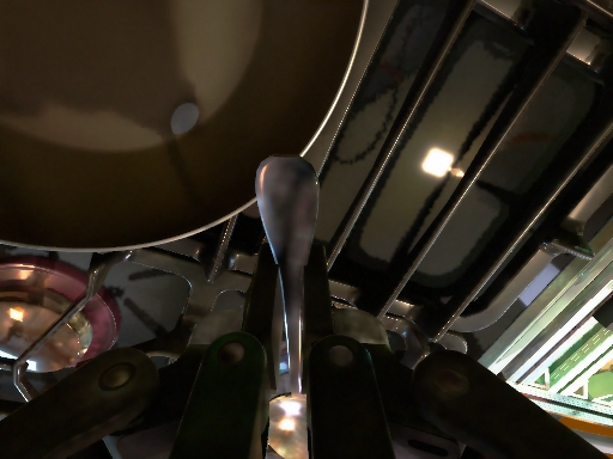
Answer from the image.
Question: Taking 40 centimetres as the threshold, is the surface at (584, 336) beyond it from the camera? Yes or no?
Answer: yes

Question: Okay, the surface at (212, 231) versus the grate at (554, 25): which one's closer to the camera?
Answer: The grate at (554, 25) is the nearer one.

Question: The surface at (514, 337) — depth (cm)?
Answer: It's roughly 33.3 centimetres from the lens.

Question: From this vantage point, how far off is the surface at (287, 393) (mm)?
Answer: Roughly 147 millimetres.

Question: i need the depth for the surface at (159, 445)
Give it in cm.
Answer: About 6.2 centimetres from the camera.

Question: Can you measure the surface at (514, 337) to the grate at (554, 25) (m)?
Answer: It's about 0.274 metres.

